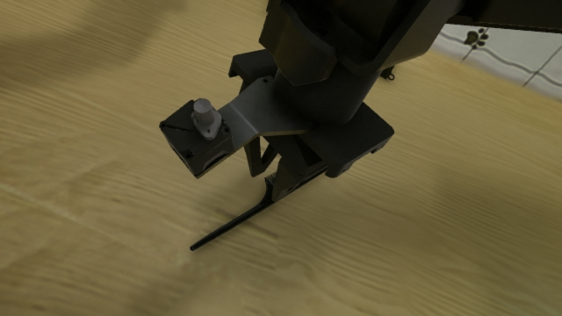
Out of the black tail comb seen at x=212, y=236 and the spot at x=388, y=36, which one is the farther away?
=> the black tail comb seen at x=212, y=236
Say the depth of the spot at x=515, y=11. Report lengths in centimeters.
=> about 20.6cm
Give the 3D distance separating the black tail comb seen at x=212, y=236 and the spot at x=388, y=36. Report lengths in centimeters.
=> about 20.2cm
What is the distance between the camera and the spot at x=202, y=168? Report lengths in centimeters.
=> about 17.2cm
